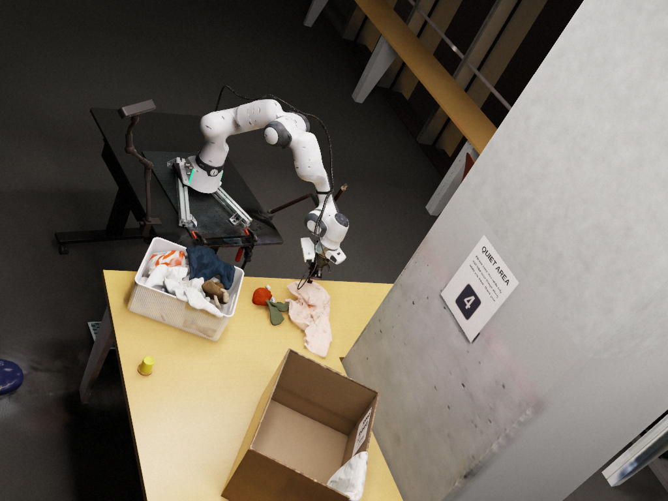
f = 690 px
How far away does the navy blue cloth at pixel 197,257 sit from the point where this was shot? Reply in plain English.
It's 9.0 feet away.
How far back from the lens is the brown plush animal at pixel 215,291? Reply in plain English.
The brown plush animal at pixel 215,291 sits about 8.5 feet away.
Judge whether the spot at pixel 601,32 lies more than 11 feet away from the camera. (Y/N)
N
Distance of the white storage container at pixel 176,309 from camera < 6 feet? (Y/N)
N
